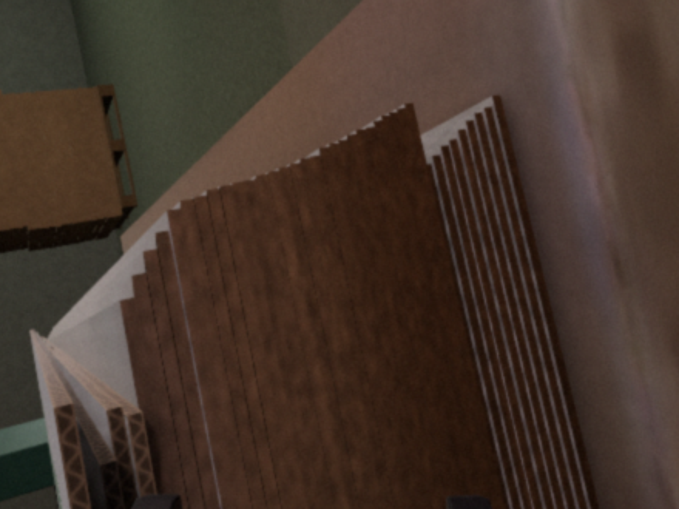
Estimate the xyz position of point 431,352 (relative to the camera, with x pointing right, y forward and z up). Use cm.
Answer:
(3.6, 27.9, -3.9)

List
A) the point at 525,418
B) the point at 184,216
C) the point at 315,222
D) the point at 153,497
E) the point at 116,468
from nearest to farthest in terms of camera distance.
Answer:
the point at 153,497, the point at 116,468, the point at 184,216, the point at 315,222, the point at 525,418

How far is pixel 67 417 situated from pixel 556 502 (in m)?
0.23

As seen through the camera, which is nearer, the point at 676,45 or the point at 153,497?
the point at 153,497

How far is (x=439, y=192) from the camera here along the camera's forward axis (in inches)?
12.46

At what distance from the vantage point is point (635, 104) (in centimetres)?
25.9

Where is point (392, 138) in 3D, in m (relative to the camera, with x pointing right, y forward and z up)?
(0.022, 0.286, 0.048)

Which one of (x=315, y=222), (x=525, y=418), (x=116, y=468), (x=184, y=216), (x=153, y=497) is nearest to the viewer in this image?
(x=153, y=497)

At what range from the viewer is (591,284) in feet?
0.97

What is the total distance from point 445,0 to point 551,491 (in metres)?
0.24

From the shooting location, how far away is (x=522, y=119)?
1.035ft

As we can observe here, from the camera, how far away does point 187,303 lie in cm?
22.6

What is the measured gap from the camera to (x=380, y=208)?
0.28 meters

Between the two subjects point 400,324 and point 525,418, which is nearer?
point 400,324

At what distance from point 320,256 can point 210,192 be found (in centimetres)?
4.7

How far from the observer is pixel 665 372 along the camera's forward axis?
270 millimetres

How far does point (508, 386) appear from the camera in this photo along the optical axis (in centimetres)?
31.5

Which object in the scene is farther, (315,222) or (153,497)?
(315,222)

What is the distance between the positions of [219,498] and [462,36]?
0.791 ft

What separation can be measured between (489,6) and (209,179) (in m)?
0.54

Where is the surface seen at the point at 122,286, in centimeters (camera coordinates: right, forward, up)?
(-7.4, 24.2, -1.1)

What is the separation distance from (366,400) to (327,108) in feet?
0.93

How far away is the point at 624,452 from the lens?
0.30 metres
